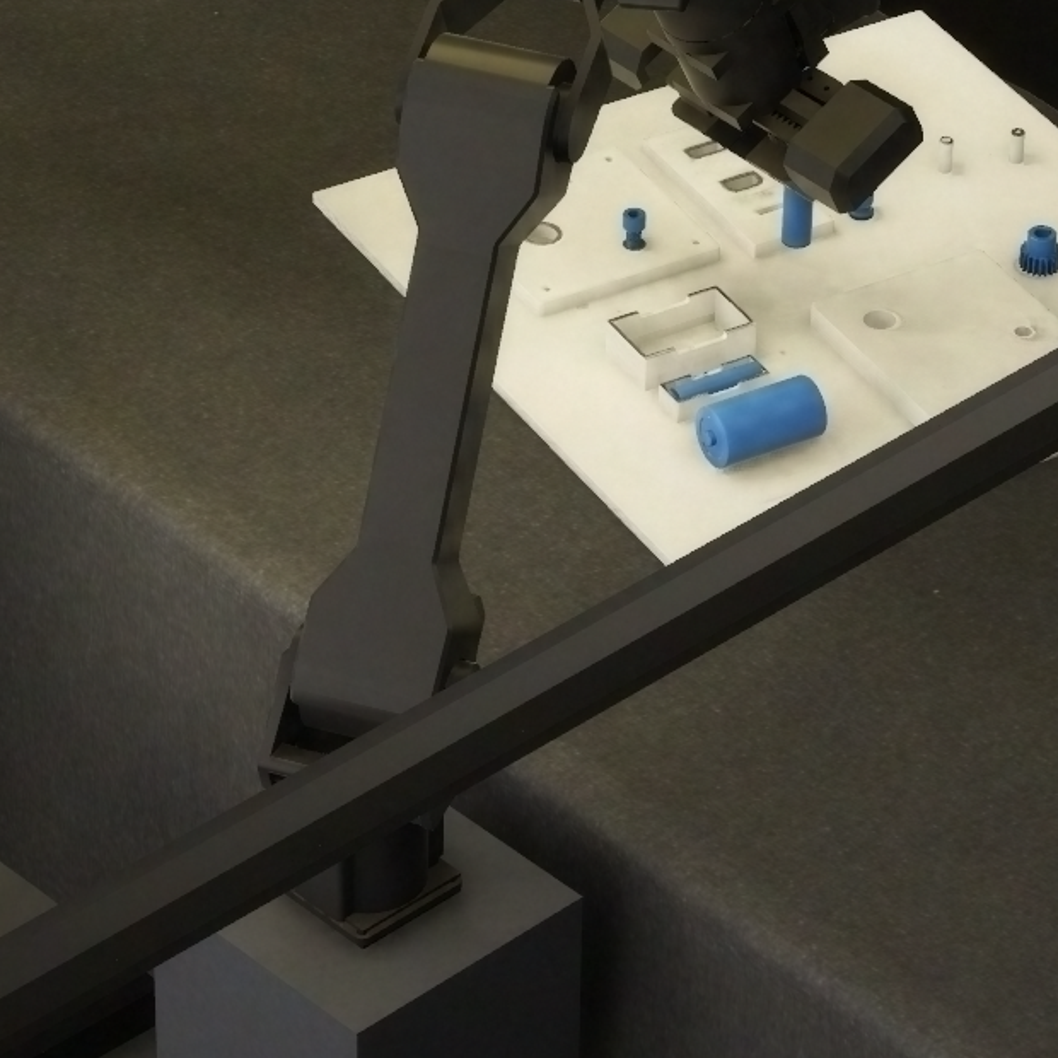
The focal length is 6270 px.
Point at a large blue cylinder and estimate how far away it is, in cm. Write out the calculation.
Position in the image: (761, 413)
Opposite edges: (698, 442), (824, 400)
Span in pixels = √((824 - 698)² + (442 - 400)²) = 133 px
Physical span ≈ 6.6 cm
Distance = focal length · physical span / span in pixels = 6270 · 6.6 / 133 = 311.1 cm
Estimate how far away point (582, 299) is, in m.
3.25
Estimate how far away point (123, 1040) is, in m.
3.90
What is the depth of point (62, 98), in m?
3.42
